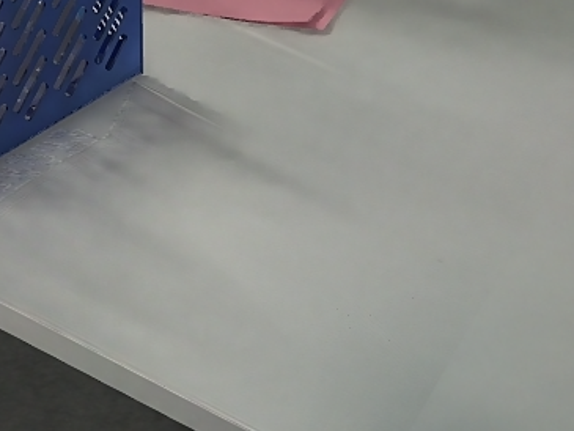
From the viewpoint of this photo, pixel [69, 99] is three hundred seventy-four centimetres away.
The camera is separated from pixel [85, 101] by three hundred seventy-five centimetres.
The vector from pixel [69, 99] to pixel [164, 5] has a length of eighteen centimetres.
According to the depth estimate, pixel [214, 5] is three hundred eighty-nine centimetres from the camera.
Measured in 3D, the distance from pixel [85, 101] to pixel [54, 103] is four centimetres.
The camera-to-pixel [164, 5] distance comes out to three hundred eighty-nine centimetres.
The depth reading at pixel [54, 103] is three hundred seventy-two centimetres.
